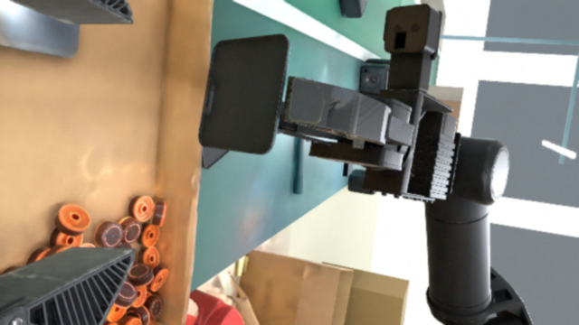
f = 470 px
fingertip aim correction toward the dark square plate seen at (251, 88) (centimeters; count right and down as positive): (+3.0, -3.2)
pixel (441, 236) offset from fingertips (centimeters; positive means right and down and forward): (+19.9, +11.7, +38.2)
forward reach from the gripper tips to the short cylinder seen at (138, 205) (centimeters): 26.7
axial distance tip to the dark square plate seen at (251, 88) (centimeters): 11.0
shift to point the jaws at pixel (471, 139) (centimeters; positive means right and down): (+22.5, +0.2)
